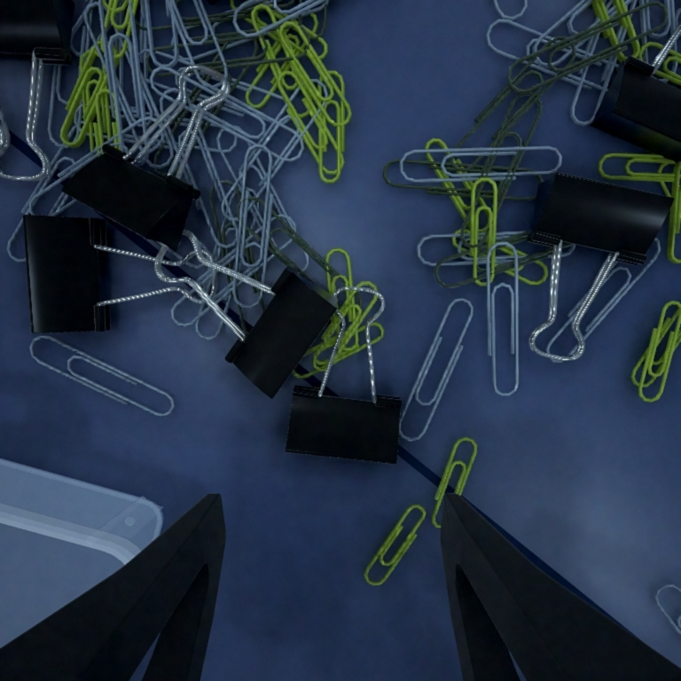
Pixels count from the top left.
Input: What's the along-axis gap between the gripper tips and the spot at column 131, row 137?
Output: 6.4 cm or so.
Input: How much further along its pointing direction must the tool tip go to reach the level of the black binder clip at column 336, row 430?
Output: Approximately 3.0 cm.
Input: how far the spot at column 426, row 333 from gripper fingers
Output: About 6.1 cm straight-line.
Input: wrist view, how much up or down to line the jaws with the black binder clip at column 336, row 430?
Output: About 0.2 cm up.
Input: How far does the hand need to go straight ahead to be even with the spot at column 407, row 593?
Output: The spot at column 407, row 593: 2.3 cm.
Input: Left or right: which way must the jaws travel to line up with the spot at column 131, row 137?
Output: Left, that's it.
Input: What lateral offset separates the spot at column 407, row 593 from the gripper's fingertips?
Output: 2.4 cm right, more or less.
Input: Looking at the wrist camera feed, what's the up/down separation between the spot at column 407, row 593 and the gripper's pointing line?
Output: Offset is 5.7 cm down.
